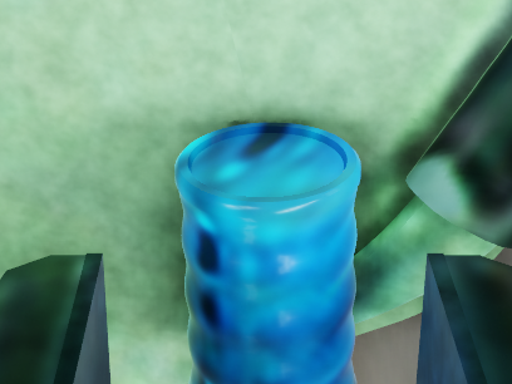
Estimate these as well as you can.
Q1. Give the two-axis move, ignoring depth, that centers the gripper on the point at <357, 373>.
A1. 1.4 cm to the right and 2.2 cm down to line up with the point at <357, 373>.

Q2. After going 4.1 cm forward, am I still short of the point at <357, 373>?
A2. No.

